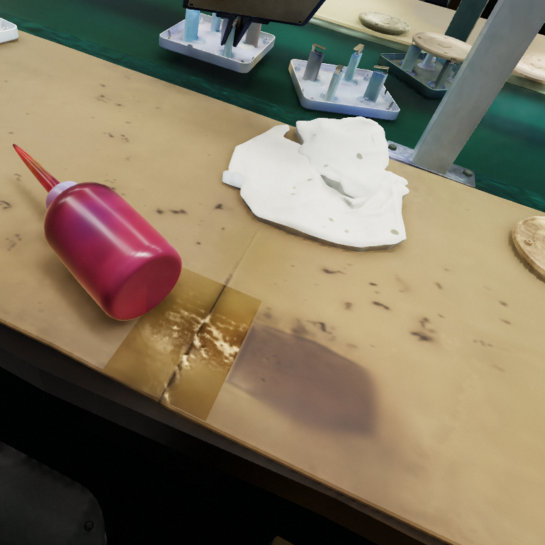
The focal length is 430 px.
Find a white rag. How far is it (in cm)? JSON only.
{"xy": [367, 199], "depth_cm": 43.5}
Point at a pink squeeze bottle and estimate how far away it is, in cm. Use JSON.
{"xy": [96, 232], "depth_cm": 28.2}
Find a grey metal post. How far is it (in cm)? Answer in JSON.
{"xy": [467, 89], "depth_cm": 46.2}
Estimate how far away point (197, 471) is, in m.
0.970
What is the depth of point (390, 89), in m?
0.708
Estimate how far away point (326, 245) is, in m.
0.403
